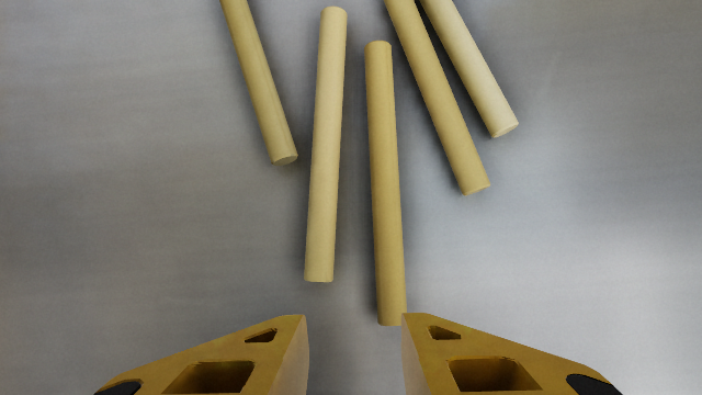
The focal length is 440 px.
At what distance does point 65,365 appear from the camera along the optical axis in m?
0.147

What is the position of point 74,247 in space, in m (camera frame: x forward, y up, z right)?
(0.153, -0.017, -0.096)

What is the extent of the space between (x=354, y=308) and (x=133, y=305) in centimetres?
7.4

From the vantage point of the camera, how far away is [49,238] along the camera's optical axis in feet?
0.505

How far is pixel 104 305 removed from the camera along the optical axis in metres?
0.149

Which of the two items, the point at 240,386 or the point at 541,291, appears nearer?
the point at 240,386

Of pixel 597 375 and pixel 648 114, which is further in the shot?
pixel 648 114

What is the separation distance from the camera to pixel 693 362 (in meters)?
0.132

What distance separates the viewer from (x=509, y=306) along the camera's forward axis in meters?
0.139

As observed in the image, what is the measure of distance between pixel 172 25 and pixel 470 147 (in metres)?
0.115

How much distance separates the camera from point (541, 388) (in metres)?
0.061

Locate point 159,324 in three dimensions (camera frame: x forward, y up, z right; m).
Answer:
(0.147, -0.042, -0.063)

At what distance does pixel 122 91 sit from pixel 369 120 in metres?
0.091

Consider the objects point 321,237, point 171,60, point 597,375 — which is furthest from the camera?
point 171,60

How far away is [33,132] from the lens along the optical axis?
16.0 centimetres

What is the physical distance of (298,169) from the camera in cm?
15.0
